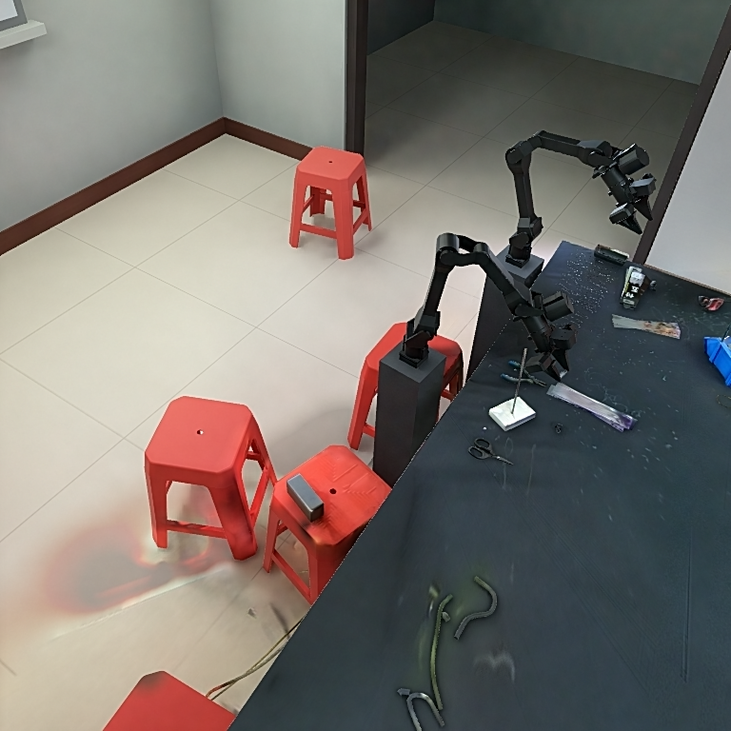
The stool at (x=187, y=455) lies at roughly 6.6 feet from the camera.
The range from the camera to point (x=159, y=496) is 6.8 feet.
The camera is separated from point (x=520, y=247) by 7.2 feet.
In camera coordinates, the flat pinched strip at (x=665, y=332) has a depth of 6.6 feet.
